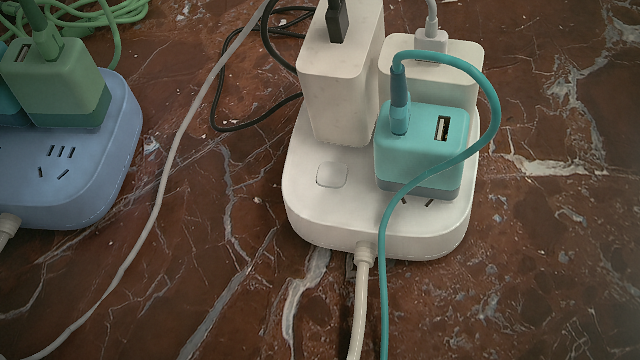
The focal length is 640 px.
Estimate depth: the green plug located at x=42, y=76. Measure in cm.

32.2

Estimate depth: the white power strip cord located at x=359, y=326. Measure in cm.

30.0

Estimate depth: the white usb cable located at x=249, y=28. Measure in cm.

31.8

